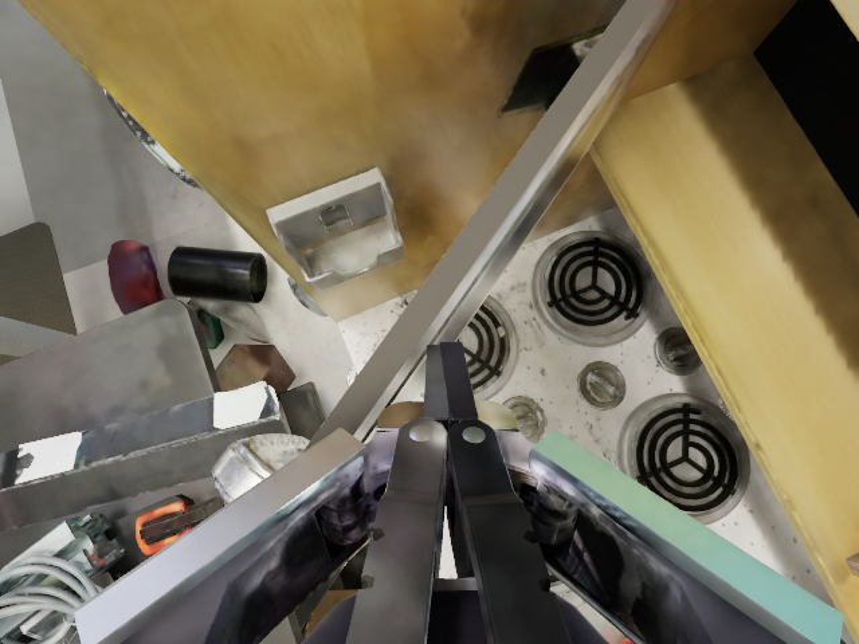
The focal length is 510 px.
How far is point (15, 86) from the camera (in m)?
1.259
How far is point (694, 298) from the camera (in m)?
0.316
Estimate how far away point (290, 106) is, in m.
0.216
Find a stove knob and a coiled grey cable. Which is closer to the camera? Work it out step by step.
Stove knob: pixel (608, 387), depth: about 52.8 cm
Coiled grey cable: pixel (27, 600), depth: about 32.4 cm
Compare the depths: 32.4 < 52.8
Answer: coiled grey cable
